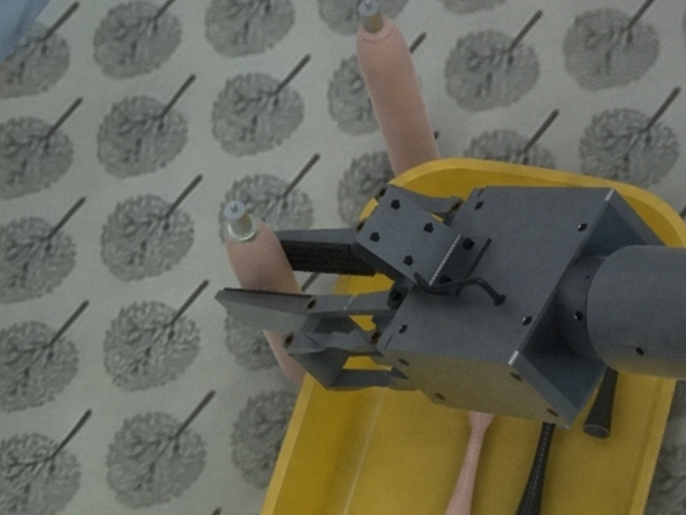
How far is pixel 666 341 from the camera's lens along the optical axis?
2.322 feet

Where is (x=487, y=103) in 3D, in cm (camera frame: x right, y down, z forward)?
(7.4, -7.9, 106.9)

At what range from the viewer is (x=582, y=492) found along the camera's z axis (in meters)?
0.956

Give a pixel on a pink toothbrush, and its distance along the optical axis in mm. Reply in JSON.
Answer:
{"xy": [258, 252], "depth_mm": 903}

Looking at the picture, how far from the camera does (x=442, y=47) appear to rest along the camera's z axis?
1.091 metres

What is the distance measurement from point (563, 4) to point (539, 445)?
0.845 ft

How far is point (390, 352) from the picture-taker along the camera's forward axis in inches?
31.68

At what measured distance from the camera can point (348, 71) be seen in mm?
1095

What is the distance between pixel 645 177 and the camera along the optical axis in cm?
103.1

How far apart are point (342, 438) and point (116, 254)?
0.170m

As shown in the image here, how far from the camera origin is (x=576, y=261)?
762mm

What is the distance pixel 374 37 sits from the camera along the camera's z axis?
0.934m

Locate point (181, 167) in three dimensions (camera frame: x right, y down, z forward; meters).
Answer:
(-0.085, -0.047, 1.086)

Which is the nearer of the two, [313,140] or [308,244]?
[308,244]

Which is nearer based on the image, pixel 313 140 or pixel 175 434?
pixel 175 434

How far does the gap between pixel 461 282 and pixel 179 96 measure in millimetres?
368

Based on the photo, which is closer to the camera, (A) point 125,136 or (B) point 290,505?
(B) point 290,505

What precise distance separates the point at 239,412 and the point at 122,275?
10.4cm
